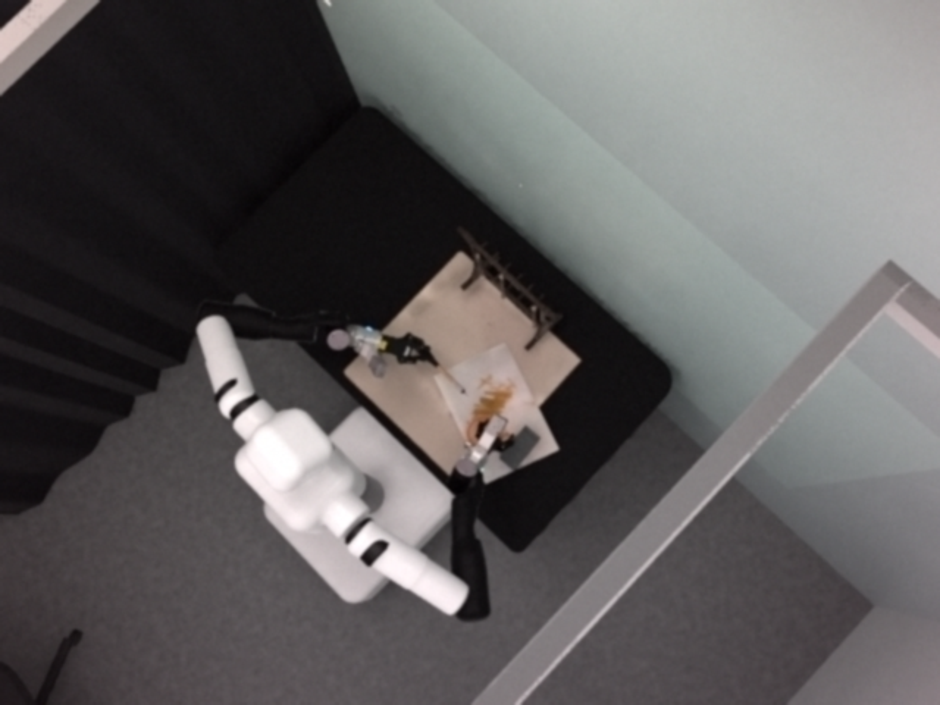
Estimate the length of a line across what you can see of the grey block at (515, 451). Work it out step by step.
Real span ≈ 11.7 cm
Edge pixels: (506, 464), (533, 431)
Span in pixels = √((533 - 506)² + (464 - 431)²) = 43 px
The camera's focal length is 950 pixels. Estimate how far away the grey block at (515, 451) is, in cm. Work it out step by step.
Depth = focal length × real span / span in pixels = 950 × 11.7 / 43 = 258.5 cm
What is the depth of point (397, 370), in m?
2.780
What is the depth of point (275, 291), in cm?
285.2
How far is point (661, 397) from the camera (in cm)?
271.5
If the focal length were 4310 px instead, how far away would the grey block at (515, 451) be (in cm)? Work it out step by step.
Depth = focal length × real span / span in pixels = 4310 × 11.7 / 43 = 1172.7 cm
